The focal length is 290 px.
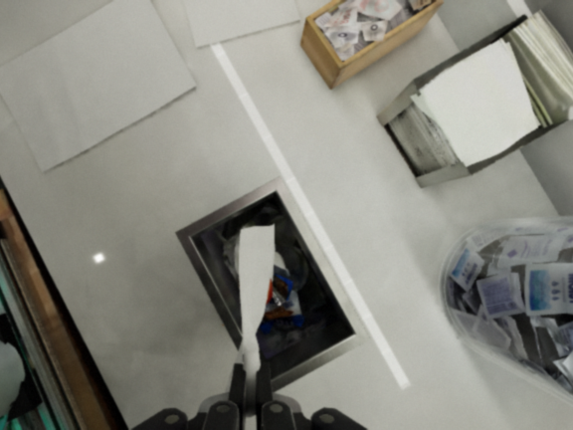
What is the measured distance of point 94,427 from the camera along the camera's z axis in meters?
0.51

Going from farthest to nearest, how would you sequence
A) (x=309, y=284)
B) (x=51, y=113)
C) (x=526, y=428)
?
(x=309, y=284) → (x=526, y=428) → (x=51, y=113)

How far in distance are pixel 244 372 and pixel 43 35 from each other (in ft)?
1.99

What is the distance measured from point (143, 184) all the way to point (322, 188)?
285 mm

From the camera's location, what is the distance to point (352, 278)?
469 mm

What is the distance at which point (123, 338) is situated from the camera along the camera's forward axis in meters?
0.43

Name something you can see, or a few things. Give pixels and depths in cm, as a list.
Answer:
- white tissue (264, 252): 26.2 cm
- wooden box (351, 56): 42.9 cm
- napkins (568, 91): 37.8 cm
- napkin (460, 105): 38.5 cm

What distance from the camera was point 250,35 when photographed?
472 millimetres

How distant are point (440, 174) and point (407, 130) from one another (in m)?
0.08

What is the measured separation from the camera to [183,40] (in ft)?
1.51

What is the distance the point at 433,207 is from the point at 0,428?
79.3cm

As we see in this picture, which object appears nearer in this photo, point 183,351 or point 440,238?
point 183,351

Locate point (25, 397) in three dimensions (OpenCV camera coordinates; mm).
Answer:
(-438, 306, 443)

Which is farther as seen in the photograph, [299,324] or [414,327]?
[299,324]

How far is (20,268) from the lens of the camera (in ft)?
1.67

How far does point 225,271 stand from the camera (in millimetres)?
732

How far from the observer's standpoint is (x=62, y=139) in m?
0.43

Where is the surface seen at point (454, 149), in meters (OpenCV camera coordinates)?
(0.203, -0.080, 0.383)
